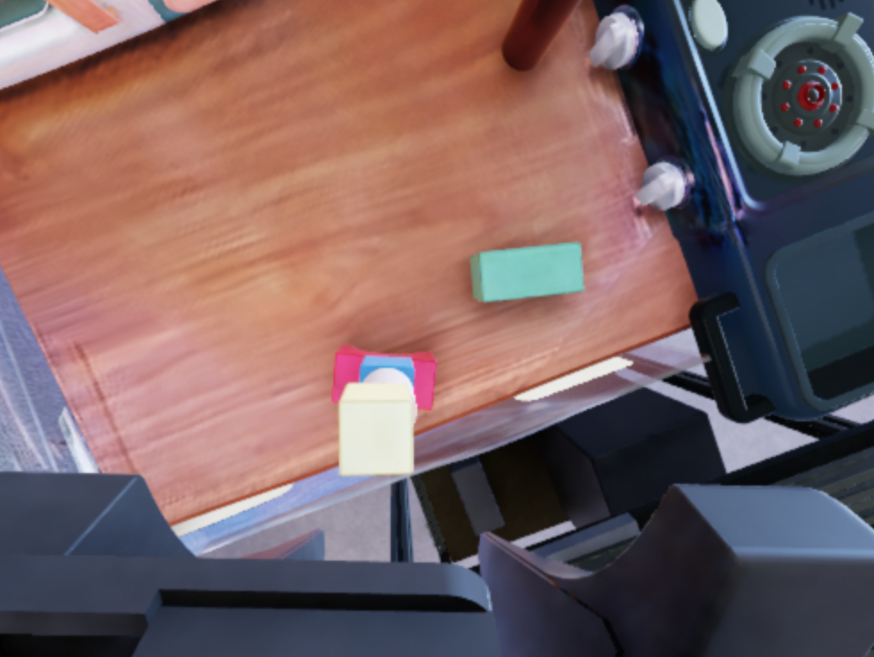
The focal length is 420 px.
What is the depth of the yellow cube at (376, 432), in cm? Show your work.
Actual size ≈ 3.6 cm
Edges: (376, 384), (376, 474)
Size in the image = 474 − 384 = 90 px
Depth = focal length × actual size / size in the image = 420 × 3.6 / 90 = 16.8 cm
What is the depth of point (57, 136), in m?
0.261
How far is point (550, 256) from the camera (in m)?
0.250
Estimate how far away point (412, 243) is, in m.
0.276
